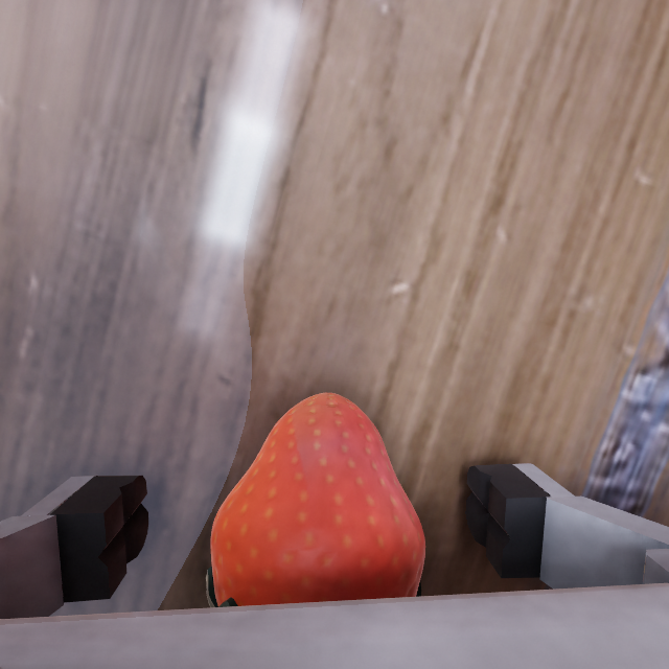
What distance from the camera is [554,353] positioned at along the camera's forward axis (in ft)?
0.316

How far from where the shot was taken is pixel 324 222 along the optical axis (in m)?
0.088

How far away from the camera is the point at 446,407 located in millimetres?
96

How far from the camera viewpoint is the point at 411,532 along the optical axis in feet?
0.213

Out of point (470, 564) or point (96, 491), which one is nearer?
point (96, 491)

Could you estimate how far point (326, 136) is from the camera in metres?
0.086

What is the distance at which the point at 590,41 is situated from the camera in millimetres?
87

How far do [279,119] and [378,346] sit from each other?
0.193ft

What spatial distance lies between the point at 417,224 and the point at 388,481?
0.060m

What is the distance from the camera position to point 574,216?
0.092 m

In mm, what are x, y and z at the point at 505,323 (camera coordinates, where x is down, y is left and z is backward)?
(-3, -44, -94)

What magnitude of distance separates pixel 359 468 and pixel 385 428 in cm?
2.9

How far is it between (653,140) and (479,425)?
84 millimetres

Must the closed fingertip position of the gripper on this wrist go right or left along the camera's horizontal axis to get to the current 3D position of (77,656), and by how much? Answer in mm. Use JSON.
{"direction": "left", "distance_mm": 17}

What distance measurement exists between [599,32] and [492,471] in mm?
107

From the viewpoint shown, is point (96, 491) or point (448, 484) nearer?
point (96, 491)

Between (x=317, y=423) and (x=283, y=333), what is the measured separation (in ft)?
0.090

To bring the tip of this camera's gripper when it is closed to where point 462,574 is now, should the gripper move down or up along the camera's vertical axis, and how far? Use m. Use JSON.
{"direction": "down", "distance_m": 0.028}

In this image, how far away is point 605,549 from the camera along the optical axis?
0.065 m

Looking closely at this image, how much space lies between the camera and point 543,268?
0.093 metres

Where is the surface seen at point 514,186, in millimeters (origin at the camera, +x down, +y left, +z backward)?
(-37, -45, -90)

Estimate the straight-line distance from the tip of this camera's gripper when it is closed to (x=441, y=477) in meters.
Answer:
0.036

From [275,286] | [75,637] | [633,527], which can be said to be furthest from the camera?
[275,286]

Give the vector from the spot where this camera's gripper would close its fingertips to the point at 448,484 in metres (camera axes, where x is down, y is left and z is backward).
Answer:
(0.001, -0.037, -0.009)

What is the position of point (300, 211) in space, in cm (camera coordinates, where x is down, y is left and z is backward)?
(-3.0, 0.8, -8.7)

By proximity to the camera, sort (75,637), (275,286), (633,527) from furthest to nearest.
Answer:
1. (275,286)
2. (633,527)
3. (75,637)

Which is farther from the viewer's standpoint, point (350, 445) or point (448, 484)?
point (448, 484)
